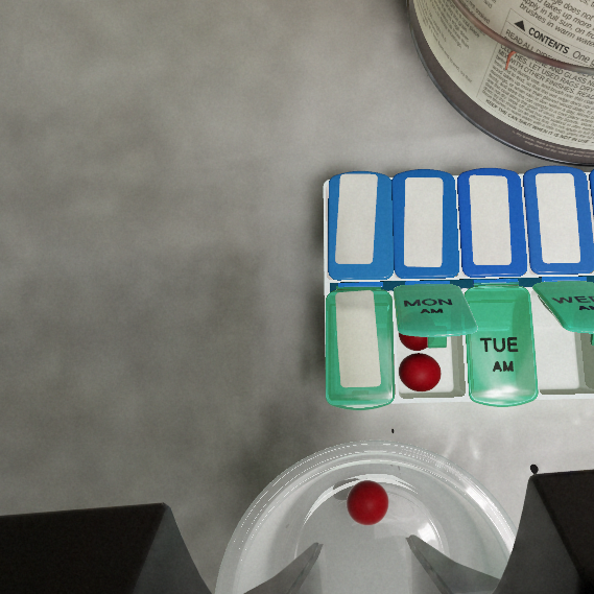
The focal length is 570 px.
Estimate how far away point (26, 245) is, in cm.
25.3
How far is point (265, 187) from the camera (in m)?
0.258
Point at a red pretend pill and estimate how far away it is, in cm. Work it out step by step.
Pixel: (367, 498)
Endpoints: (352, 487), (383, 518)
Size in the image = √((383 − 352)² + (518 − 487)²) = 44 px
True size ≈ 1.6 cm
Distance from the camera = focal length × true size ÷ size in the image = 570 × 1.6 ÷ 44 = 20.7 cm
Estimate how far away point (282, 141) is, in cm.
26.2
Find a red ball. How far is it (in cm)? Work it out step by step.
Pixel: (423, 369)
Endpoints: (398, 372), (441, 372)
Size in the image = 441 − 398 = 43 px
True size ≈ 1.7 cm
Distance from the camera = focal length × true size ÷ size in the image = 570 × 1.7 ÷ 43 = 22.5 cm
